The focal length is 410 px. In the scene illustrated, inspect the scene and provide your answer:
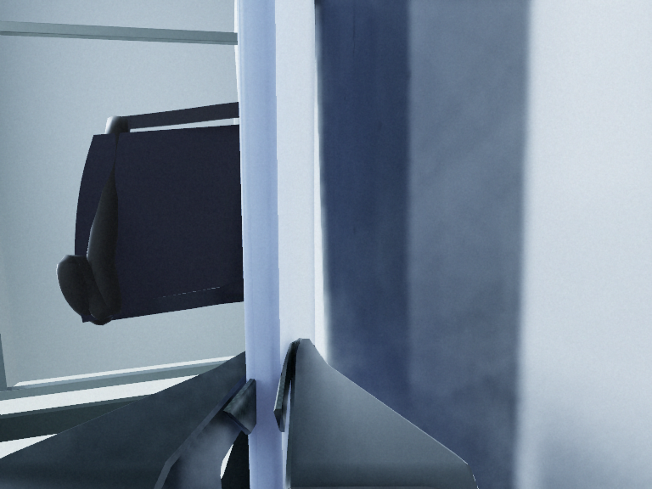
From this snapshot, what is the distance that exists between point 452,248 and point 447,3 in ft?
0.250

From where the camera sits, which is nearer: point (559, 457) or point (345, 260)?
point (559, 457)

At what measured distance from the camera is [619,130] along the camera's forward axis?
75mm

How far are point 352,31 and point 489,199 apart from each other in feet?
0.477

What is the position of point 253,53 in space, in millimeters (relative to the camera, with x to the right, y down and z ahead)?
(-12, -33, 70)

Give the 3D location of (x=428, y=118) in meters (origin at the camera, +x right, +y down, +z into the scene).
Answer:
(0.036, -0.044, 0.142)

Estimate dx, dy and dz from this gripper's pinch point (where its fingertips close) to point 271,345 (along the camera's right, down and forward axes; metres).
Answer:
(0.001, -0.017, -0.044)

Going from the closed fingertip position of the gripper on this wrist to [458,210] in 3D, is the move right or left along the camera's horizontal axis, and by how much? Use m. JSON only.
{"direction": "right", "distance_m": 0.052}

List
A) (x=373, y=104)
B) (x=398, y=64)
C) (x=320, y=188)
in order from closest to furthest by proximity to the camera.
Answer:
(x=398, y=64) → (x=373, y=104) → (x=320, y=188)

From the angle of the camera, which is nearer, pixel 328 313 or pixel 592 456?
pixel 592 456

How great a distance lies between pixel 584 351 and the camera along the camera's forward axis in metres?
0.085

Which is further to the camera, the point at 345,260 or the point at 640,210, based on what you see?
the point at 345,260

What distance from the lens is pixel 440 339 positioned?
144mm

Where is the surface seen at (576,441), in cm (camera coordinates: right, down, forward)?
(5.5, 4.3, 8.9)

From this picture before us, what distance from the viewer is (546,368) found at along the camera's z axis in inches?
3.77

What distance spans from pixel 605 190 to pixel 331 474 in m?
0.072

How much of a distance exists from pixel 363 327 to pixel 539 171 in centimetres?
15.1

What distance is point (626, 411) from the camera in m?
0.077

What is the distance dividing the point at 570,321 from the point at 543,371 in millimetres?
16

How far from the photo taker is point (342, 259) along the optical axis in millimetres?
261

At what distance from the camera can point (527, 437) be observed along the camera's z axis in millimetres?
104

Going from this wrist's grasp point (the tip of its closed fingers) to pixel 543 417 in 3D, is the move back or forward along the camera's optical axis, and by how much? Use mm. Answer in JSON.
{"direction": "back", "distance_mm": 23}

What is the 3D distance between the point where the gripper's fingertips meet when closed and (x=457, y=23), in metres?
0.114

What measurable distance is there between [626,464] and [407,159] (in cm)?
11.5

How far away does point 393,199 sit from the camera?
17.6 cm

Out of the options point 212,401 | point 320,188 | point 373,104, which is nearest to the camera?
point 212,401

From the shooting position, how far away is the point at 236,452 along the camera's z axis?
9.8 centimetres
